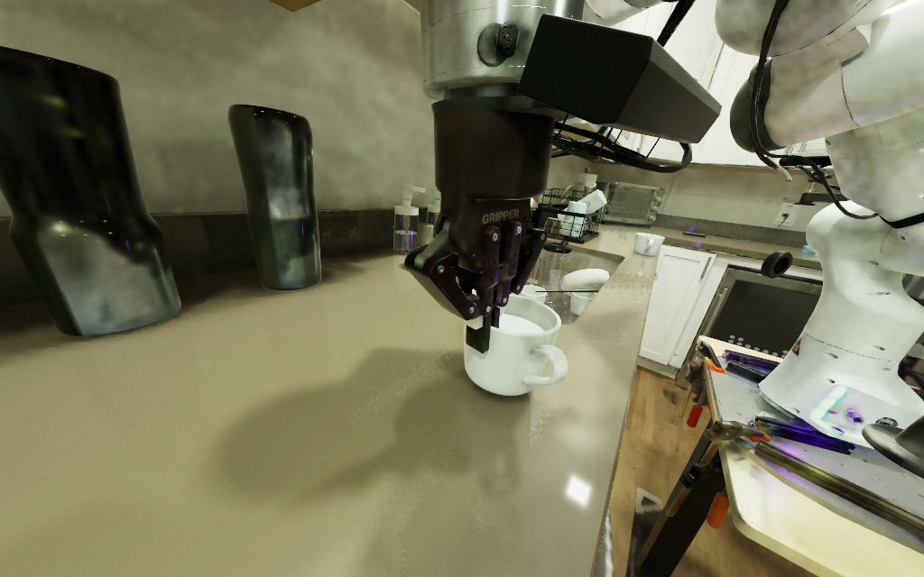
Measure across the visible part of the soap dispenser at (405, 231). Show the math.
Real span ≈ 9.6 cm
Edge pixels: (405, 254), (406, 215)
Span in pixels = √((406 - 405)² + (254 - 215)²) = 39 px
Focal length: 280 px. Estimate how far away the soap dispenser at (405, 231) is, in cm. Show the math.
Distance from the camera = focal length · real span / span in pixels = 280 · 9.6 / 39 = 68.9 cm
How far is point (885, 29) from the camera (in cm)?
27.9
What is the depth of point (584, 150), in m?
0.120
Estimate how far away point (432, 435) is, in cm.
22.9
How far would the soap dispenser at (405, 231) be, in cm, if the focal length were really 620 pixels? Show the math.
Distance from the camera = focal length · real span / span in pixels = 620 · 9.6 / 39 = 152.6 cm
